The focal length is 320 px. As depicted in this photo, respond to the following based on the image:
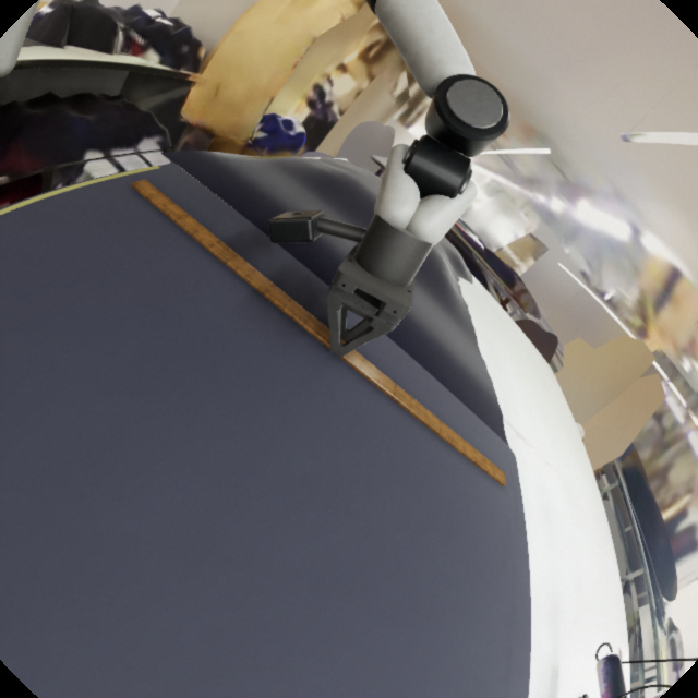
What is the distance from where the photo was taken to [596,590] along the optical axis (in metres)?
0.481

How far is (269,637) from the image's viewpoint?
0.422 ft

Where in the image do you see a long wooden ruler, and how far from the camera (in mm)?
(287, 303), 325 mm

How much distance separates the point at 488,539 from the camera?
1.008 ft

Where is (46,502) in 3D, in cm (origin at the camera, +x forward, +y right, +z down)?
(9.8, -15.4, 7.8)

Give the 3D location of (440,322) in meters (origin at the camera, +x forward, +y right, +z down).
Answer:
(0.683, 0.199, -0.058)

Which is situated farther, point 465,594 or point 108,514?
point 465,594

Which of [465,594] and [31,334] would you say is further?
[465,594]

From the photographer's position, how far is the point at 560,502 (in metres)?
0.609

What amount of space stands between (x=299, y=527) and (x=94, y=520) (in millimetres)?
130

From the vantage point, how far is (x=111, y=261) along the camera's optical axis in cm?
21.0

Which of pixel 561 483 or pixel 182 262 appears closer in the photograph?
pixel 182 262

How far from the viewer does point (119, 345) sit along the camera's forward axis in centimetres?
18.1

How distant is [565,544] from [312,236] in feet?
2.522

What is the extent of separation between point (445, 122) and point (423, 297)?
1.807 ft

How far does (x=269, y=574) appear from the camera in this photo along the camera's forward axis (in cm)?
15.8

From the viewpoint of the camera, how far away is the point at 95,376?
0.157 metres

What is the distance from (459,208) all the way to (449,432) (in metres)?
0.264
